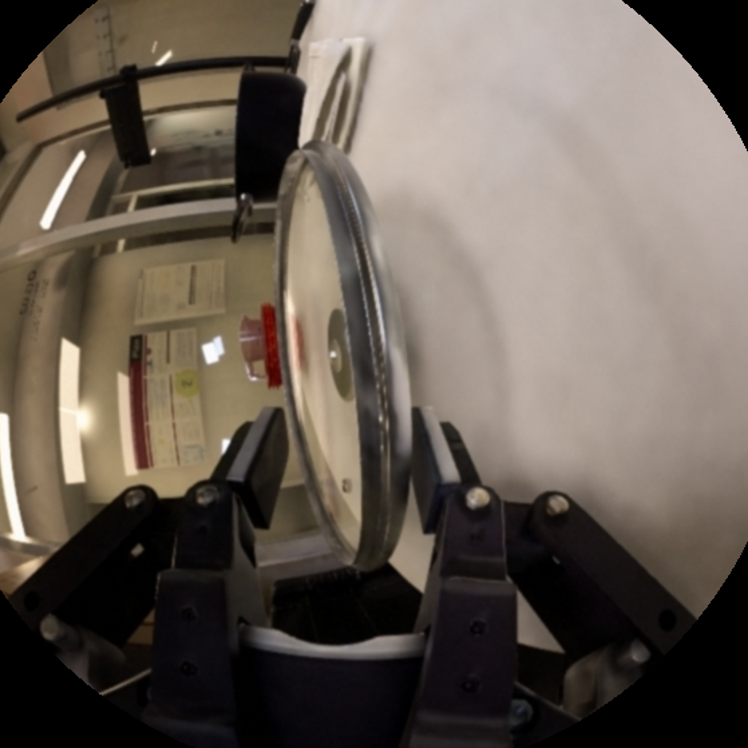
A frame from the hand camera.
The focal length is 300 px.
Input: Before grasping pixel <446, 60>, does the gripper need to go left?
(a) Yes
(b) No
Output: b
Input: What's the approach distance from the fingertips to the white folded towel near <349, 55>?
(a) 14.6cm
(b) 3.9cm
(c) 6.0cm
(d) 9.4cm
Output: a
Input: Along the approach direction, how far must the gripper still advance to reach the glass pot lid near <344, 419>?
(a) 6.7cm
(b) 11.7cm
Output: a
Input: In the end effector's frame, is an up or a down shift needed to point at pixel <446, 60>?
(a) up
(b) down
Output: a
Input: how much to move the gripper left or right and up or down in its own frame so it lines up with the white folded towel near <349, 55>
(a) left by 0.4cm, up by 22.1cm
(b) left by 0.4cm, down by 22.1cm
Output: a
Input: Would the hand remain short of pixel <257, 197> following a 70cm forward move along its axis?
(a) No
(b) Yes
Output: a
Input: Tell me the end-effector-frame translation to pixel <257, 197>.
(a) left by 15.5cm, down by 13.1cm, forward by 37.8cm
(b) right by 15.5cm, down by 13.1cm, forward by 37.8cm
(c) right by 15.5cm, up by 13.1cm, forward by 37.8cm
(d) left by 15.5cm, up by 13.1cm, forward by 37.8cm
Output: d
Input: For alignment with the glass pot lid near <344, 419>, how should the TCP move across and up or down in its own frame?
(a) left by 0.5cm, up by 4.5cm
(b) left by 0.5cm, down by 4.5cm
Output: b
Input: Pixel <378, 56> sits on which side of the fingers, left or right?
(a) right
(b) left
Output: a
